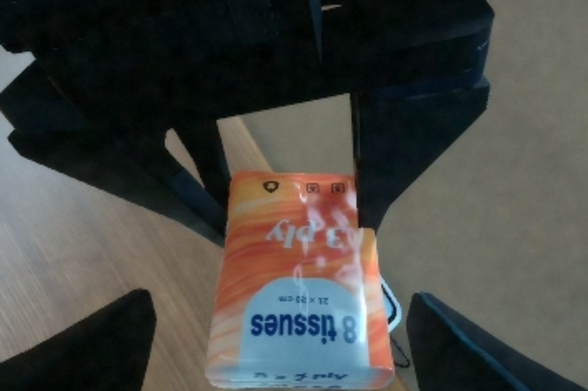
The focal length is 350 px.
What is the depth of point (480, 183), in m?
0.380
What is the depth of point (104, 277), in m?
0.307
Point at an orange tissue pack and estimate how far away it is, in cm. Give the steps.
Position in the image: (303, 262)
Edges: (299, 387), (303, 173)
Span in pixels = sqrt((303 - 299)**2 + (387 - 173)**2) = 214 px
Actual span ~ 7.1 cm
Depth = focal length * actual span / span in pixels = 350 * 7.1 / 214 = 11.6 cm
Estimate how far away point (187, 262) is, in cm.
36.8
